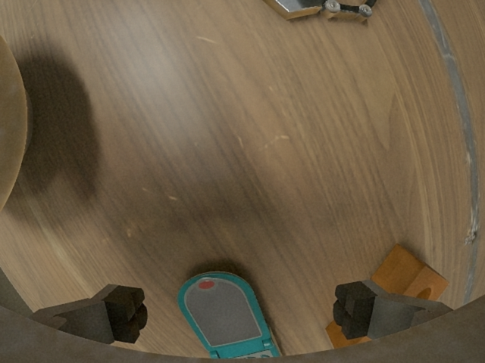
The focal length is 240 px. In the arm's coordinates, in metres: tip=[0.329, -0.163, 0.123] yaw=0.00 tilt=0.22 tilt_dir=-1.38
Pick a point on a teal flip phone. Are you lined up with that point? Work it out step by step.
Teal flip phone: pixel (215, 324)
Spot straight below the gripper: (234, 233)
Offset right in the image ≈ -0.015 m
Offset up in the image ≈ -0.065 m
Image right, in the arm's axes = (cos(yaw), sin(yaw)) = (cos(0.00), sin(0.00)) = (1.000, 0.000)
Image up, in the arm's axes = (-sin(yaw), cos(yaw)) = (0.000, 1.000)
Move = offset right × image right + offset up × image up = -0.015 × (1.000, 0.000) + (-0.065) × (0.000, 1.000) = (-0.015, -0.065) m
New position = tip + move = (0.329, -0.163) + (-0.015, -0.065) = (0.314, -0.228) m
Length of the move = √((-0.015)² + (-0.065)²) = 0.067 m
Lined up (within 0.02 m)? 0.067 ≥ 0.02, so no
